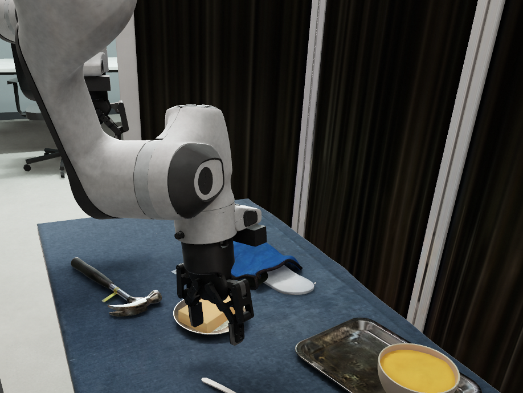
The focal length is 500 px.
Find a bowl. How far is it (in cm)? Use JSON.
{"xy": [405, 368], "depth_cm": 76.0}
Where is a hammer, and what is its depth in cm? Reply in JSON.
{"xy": [138, 308], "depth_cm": 94.3}
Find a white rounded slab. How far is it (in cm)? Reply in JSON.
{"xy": [280, 279], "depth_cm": 106.6}
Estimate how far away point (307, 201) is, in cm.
147.9
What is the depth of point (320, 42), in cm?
127.7
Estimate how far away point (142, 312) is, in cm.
95.4
